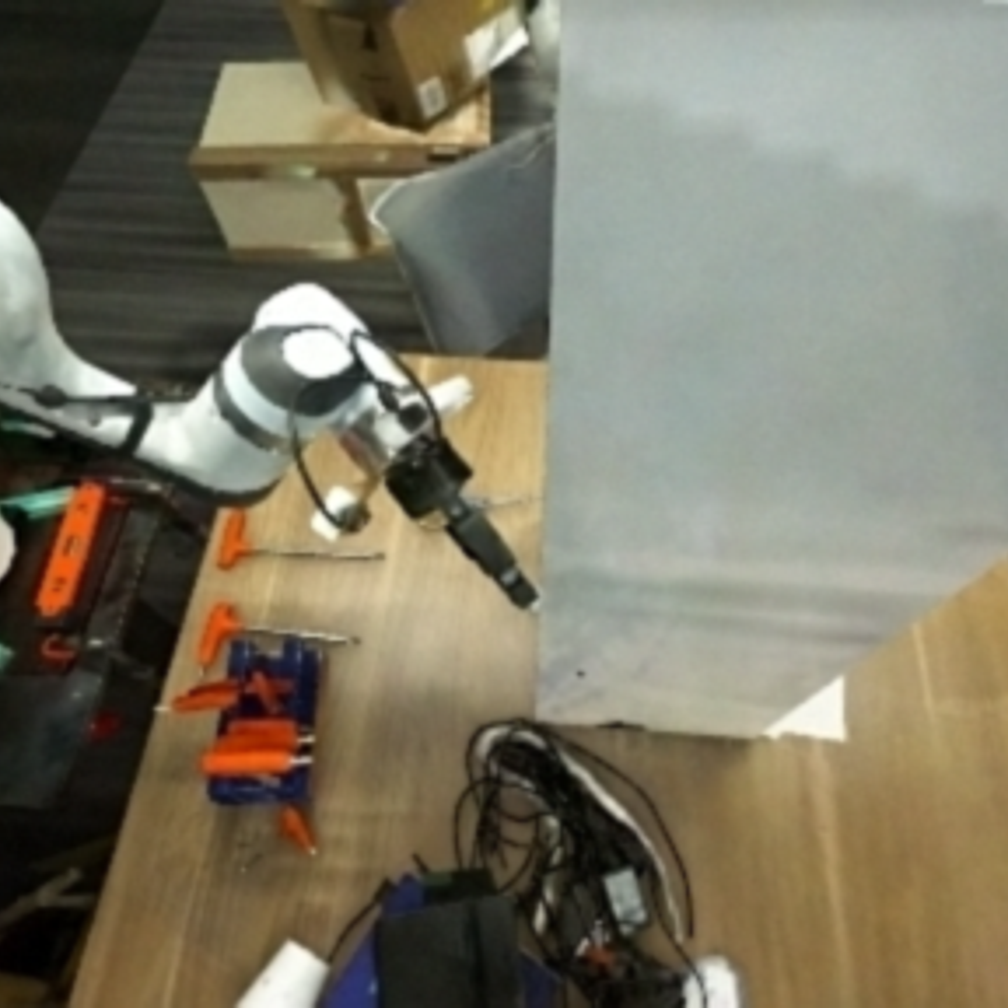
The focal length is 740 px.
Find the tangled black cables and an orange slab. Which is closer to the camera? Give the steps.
Tangled black cables: pixel (586, 936), depth ≈ 83.4 cm
Orange slab: pixel (78, 551), depth ≈ 98.5 cm
Depths: 83.4 < 98.5
Closer to the camera: tangled black cables
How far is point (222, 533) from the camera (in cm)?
113.0
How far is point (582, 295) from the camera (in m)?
0.29
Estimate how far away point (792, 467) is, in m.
0.39
